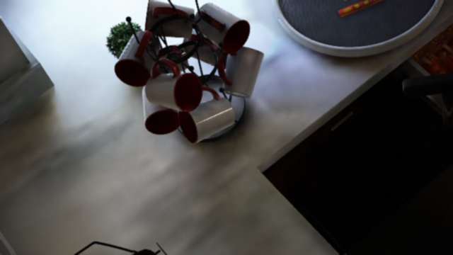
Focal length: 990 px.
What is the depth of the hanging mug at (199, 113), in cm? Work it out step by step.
Actual span ~ 12.9 cm
Endpoints: (179, 124), (228, 99)
Apparent span = sqrt((228 - 179)**2 + (124 - 99)**2) = 55 px
Depth = focal length * actual span / apparent span = 990 * 12.9 / 55 = 232.2 cm
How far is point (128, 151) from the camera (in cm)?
248.4
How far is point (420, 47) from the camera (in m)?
2.492
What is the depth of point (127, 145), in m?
2.493
